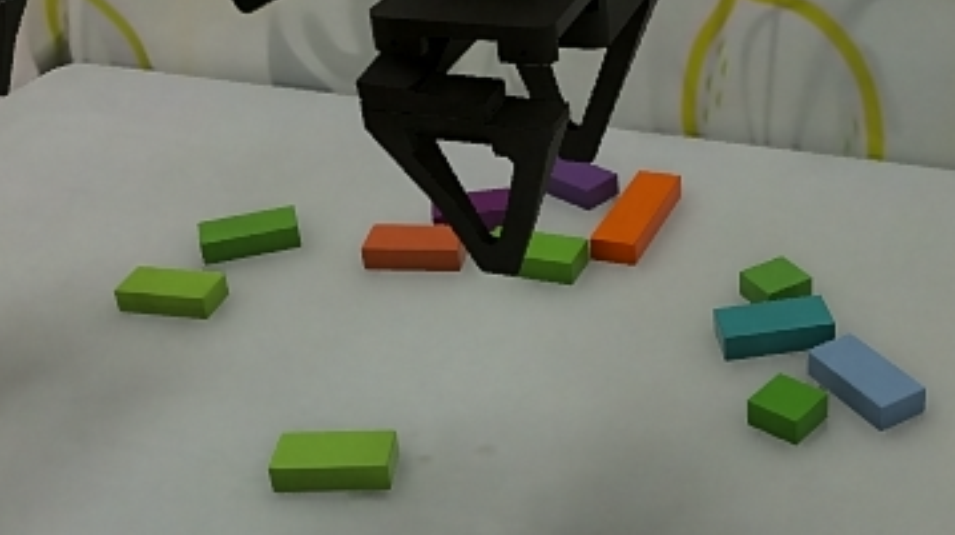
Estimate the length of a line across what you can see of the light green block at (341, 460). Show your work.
Actual size: about 5.8 cm
Edges: (271, 463), (398, 459)
Size in pixels = sqrt((398 - 271)^2 + (463 - 459)^2) = 127 px
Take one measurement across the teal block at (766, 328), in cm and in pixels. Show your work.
Actual size: about 6.2 cm
Edges: (715, 335), (835, 319)
Size in pixels = sqrt((835 - 715)^2 + (335 - 319)^2) = 121 px
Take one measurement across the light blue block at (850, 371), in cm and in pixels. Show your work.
Actual size: about 6.1 cm
Edges: (816, 346), (914, 417)
Size in pixels = sqrt((914 - 816)^2 + (417 - 346)^2) = 121 px
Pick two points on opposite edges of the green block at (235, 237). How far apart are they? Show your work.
Actual size: about 5.7 cm
Edges: (200, 244), (297, 226)
Size in pixels = sqrt((297 - 200)^2 + (244 - 226)^2) = 99 px
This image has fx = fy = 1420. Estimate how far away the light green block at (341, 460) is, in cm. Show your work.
Depth = focal length * actual size / size in pixels = 1420 * 5.8 / 127 = 64.9 cm
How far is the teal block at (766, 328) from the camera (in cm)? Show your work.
Depth = focal length * actual size / size in pixels = 1420 * 6.2 / 121 = 72.8 cm
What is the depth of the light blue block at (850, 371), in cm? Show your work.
Depth = focal length * actual size / size in pixels = 1420 * 6.1 / 121 = 71.6 cm
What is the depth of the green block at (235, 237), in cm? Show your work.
Depth = focal length * actual size / size in pixels = 1420 * 5.7 / 99 = 81.8 cm
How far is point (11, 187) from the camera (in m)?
0.953
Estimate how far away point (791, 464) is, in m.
0.657
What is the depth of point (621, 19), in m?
0.504
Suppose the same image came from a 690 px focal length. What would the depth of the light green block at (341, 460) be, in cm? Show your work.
Depth = focal length * actual size / size in pixels = 690 * 5.8 / 127 = 31.5 cm
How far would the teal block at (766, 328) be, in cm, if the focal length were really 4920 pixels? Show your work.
Depth = focal length * actual size / size in pixels = 4920 * 6.2 / 121 = 252.1 cm
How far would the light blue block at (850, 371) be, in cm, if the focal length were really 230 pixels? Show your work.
Depth = focal length * actual size / size in pixels = 230 * 6.1 / 121 = 11.6 cm
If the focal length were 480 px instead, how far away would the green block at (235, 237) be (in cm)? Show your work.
Depth = focal length * actual size / size in pixels = 480 * 5.7 / 99 = 27.6 cm
